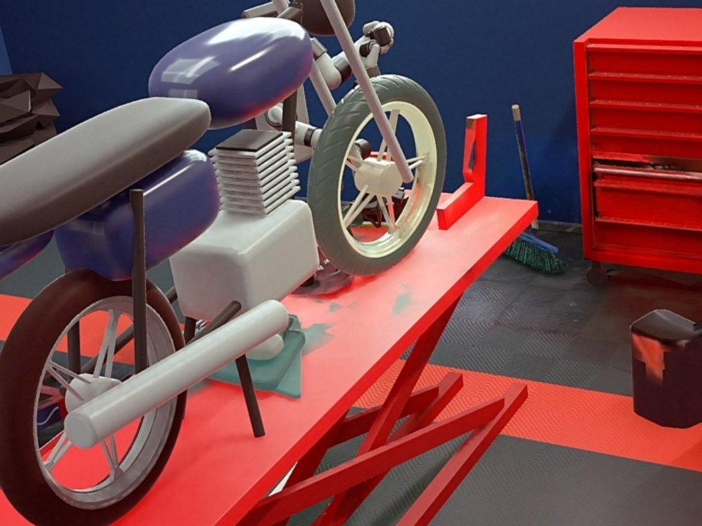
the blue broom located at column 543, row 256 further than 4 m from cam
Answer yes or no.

yes

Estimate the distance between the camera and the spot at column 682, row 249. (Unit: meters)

4.73

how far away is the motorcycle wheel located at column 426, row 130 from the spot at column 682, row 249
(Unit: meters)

1.37

